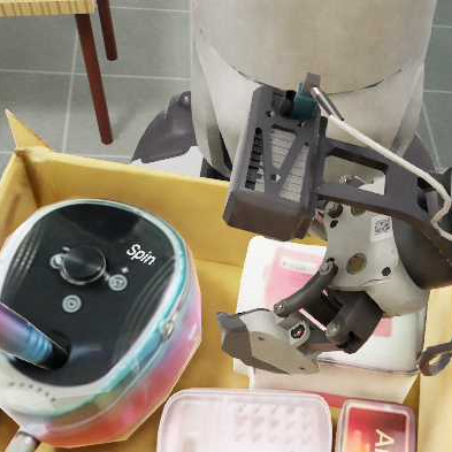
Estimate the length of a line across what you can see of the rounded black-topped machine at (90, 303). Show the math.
Actual size ≈ 17.9 cm
Opposite edges: (72, 196), (113, 441)
Size in pixels = sqrt((113 - 72)^2 + (441 - 196)^2) = 248 px
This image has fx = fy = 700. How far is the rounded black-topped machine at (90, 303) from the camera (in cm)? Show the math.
Distance = focal length * actual size / size in pixels = 700 * 17.9 / 248 = 50.5 cm
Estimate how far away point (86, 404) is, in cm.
44.1
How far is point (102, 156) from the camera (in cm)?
172.0
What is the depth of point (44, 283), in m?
0.47
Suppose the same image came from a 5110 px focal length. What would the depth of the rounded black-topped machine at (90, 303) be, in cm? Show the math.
Distance = focal length * actual size / size in pixels = 5110 * 17.9 / 248 = 368.8 cm
